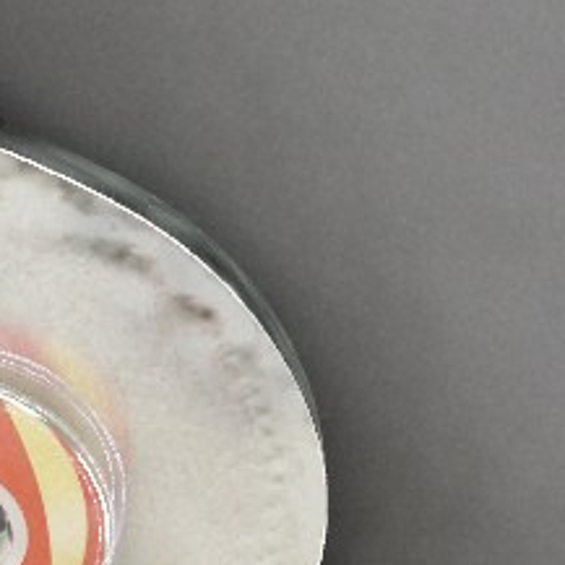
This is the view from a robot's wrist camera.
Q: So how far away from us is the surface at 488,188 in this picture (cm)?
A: 24.7 centimeters
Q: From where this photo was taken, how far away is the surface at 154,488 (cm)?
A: 24.7 centimeters
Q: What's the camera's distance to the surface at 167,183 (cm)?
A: 24.5 centimeters
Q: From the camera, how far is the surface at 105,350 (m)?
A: 0.237 meters
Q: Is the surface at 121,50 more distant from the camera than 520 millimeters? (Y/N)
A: N
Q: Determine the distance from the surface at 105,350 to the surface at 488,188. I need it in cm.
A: 8.4 centimeters
